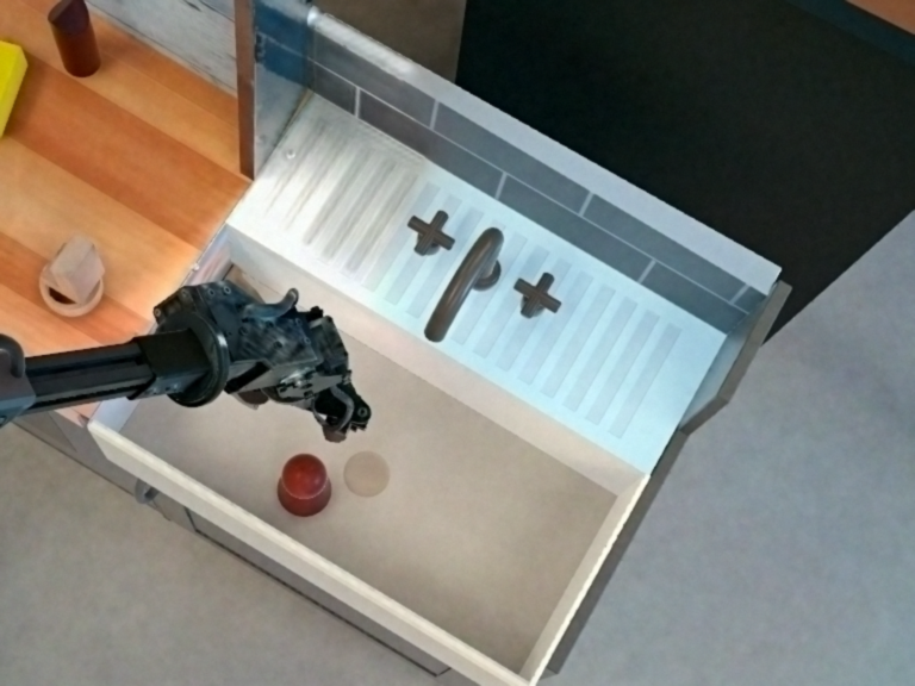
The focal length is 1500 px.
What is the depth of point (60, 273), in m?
0.94
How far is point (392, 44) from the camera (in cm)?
167.1
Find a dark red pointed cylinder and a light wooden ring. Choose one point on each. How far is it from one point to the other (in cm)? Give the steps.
Dark red pointed cylinder: pixel (80, 37), depth ≈ 99.4 cm
Light wooden ring: pixel (91, 300), depth ≈ 99.1 cm
Offset in the image plane ≈ 17.5 cm
Depth offset = 99.4 - 99.1 = 0.3 cm
Total distance = √(offset in the image plane² + depth offset²) = √(17.5² + 0.3²) = 17.5 cm
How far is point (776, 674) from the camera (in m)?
1.53
